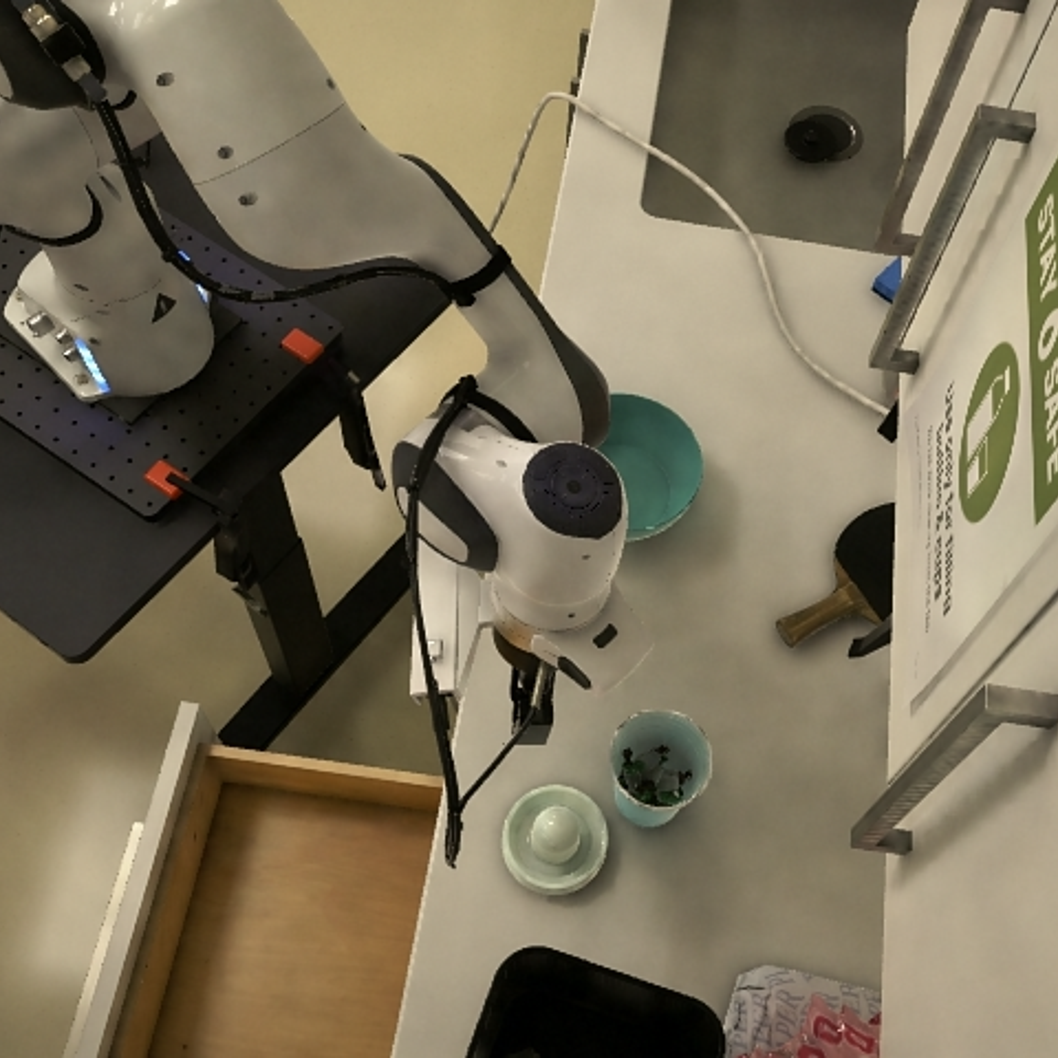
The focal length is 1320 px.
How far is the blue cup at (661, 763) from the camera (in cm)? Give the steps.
Physical size ≈ 11.1 cm
Endpoints: (661, 709), (661, 823)
Apparent size = 823 - 709 = 114 px
Distance = focal length · physical size / apparent size = 1320 · 11.1 / 114 = 128.5 cm
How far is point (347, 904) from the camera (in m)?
1.371
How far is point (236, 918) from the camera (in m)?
1.353
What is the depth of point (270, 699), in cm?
210.5
